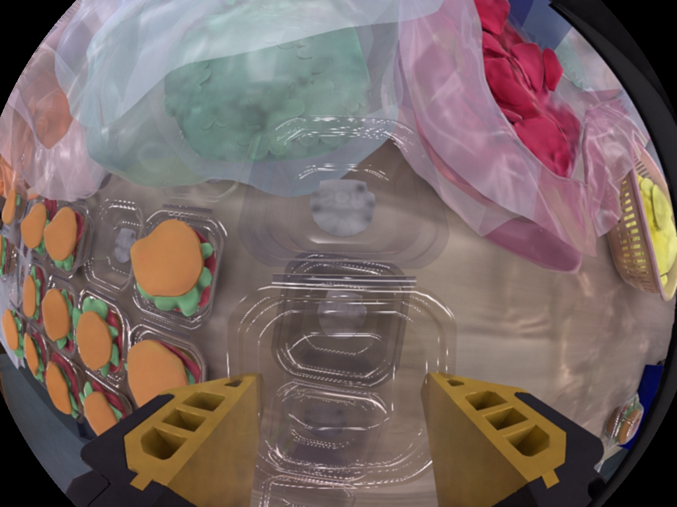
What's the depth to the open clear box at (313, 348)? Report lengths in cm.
The camera is 9.9 cm from the open clear box at (313, 348).
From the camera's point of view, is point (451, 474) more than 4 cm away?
Yes
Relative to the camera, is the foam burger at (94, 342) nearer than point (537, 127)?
Yes
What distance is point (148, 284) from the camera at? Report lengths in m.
Approximately 0.135 m.
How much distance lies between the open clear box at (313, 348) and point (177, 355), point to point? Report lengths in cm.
Straight line: 11.7 cm.
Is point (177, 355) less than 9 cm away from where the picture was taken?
No
